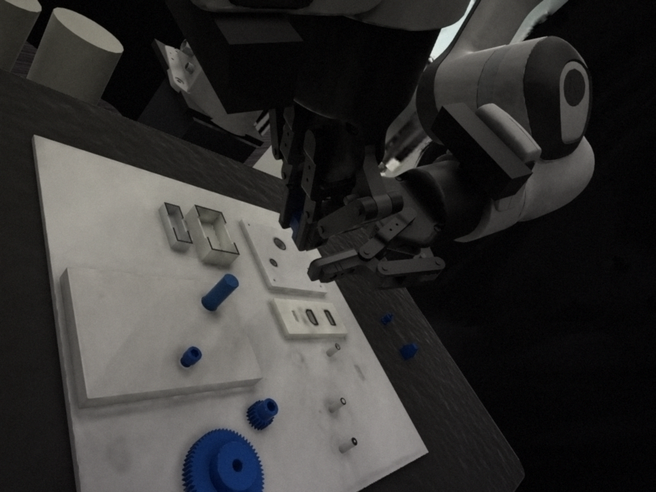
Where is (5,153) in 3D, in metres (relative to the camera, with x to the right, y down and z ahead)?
(-0.278, -0.080, 0.358)

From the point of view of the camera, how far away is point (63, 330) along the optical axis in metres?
0.285

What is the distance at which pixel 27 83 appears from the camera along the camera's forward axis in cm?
44.0

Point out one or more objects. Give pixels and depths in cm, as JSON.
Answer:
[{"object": "large blue gear", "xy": [220, 469], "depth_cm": 27.6}, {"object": "blue peg", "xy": [225, 287], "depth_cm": 36.4}, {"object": "small blue gear", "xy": [265, 411], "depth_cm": 33.7}]

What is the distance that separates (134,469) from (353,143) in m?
0.238

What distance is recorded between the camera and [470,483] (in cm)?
53.2

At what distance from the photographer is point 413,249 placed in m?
0.358

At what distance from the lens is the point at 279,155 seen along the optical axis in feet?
0.927

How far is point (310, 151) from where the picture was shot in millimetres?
223

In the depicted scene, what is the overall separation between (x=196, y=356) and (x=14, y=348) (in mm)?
115

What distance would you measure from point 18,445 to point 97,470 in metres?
0.044

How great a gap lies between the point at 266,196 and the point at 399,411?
376mm

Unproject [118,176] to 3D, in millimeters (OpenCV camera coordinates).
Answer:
(-219, -73, 434)

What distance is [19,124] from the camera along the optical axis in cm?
39.2

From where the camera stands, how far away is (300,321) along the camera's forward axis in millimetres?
477

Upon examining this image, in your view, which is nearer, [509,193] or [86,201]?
[509,193]

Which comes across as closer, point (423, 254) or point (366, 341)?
point (423, 254)

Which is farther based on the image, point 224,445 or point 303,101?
point 224,445
